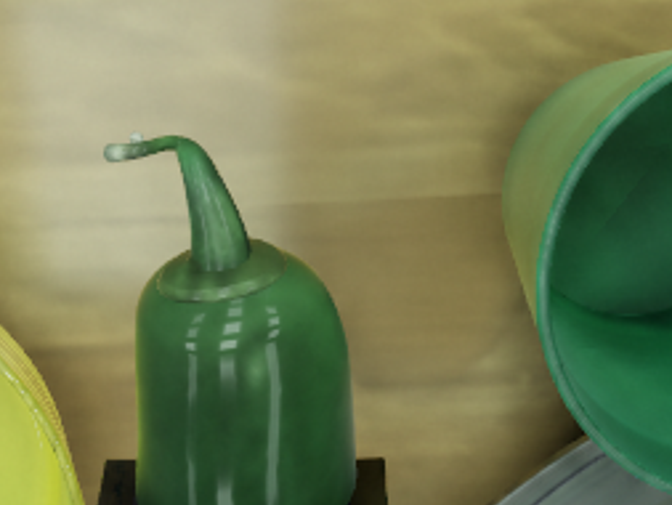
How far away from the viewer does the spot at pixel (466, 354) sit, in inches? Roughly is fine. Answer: roughly 11 in
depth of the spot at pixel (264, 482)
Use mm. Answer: roughly 161 mm
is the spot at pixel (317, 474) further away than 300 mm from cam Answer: no
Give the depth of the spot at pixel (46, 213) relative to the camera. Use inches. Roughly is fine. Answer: roughly 10 in
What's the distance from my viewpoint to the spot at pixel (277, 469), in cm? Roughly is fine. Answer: roughly 16 cm
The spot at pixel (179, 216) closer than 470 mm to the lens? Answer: yes
